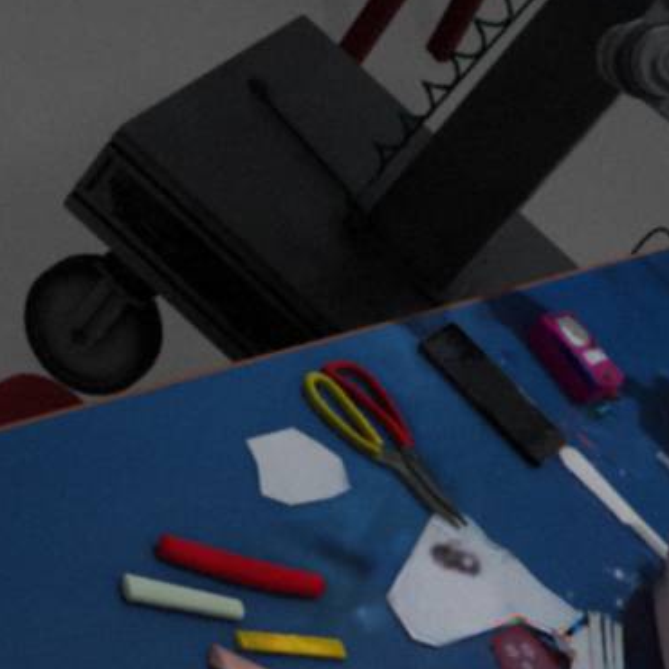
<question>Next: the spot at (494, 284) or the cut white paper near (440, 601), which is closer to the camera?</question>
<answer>the cut white paper near (440, 601)</answer>
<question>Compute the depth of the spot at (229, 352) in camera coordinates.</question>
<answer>308 cm</answer>
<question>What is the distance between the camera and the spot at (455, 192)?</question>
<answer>312 cm</answer>
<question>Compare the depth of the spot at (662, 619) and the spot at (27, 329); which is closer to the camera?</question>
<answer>the spot at (662, 619)</answer>
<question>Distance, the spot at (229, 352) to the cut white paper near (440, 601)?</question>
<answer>100 cm</answer>
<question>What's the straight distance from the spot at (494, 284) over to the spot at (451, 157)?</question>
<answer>26 cm</answer>
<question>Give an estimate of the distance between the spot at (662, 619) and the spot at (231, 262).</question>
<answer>92 cm</answer>
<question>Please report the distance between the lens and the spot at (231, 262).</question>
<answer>303 cm</answer>
